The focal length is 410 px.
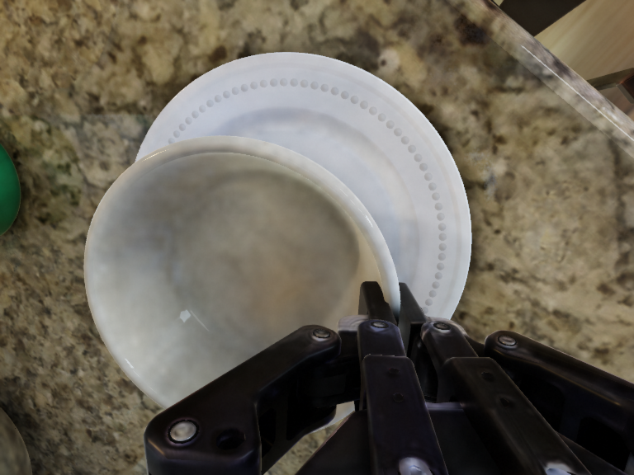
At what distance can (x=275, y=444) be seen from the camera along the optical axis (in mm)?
103

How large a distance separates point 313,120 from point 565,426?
0.518 feet

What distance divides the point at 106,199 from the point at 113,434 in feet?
0.761

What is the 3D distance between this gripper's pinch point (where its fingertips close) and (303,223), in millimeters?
54

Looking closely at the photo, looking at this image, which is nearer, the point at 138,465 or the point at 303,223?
the point at 303,223

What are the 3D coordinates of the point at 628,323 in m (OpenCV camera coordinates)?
(0.154, 0.043, 0.200)

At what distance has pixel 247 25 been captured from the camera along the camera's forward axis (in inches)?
7.99

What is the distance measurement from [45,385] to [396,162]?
0.306 meters

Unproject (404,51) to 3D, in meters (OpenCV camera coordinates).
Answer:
(0.041, -0.087, 0.190)

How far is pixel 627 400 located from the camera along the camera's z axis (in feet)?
0.310

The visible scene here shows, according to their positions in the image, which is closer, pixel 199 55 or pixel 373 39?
pixel 373 39

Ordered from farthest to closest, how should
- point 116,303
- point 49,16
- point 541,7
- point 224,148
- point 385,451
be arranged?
point 541,7
point 49,16
point 116,303
point 224,148
point 385,451

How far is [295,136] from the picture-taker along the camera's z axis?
8.15 inches

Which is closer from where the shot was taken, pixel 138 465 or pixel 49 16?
pixel 49 16

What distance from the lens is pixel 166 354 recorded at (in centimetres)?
19.4

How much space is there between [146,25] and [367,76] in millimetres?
123

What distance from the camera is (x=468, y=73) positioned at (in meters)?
0.187

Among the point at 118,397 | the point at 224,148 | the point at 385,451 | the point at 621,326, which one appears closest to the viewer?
the point at 385,451

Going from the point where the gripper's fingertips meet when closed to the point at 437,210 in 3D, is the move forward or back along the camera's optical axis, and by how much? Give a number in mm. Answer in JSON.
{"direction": "forward", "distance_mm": 26}

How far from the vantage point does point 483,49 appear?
0.183 metres

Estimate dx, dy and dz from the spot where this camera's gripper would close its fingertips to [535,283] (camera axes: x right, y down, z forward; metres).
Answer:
(0.084, -0.004, 0.035)

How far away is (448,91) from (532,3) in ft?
1.667

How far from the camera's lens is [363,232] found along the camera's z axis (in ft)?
0.460

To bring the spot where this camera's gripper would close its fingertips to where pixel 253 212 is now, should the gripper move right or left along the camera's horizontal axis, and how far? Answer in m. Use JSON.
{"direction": "left", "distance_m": 0.058}

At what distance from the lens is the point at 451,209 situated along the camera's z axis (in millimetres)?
194

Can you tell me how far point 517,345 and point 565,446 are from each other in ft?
0.141

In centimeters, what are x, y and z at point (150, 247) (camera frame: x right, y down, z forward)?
(-7.9, 0.5, 19.1)
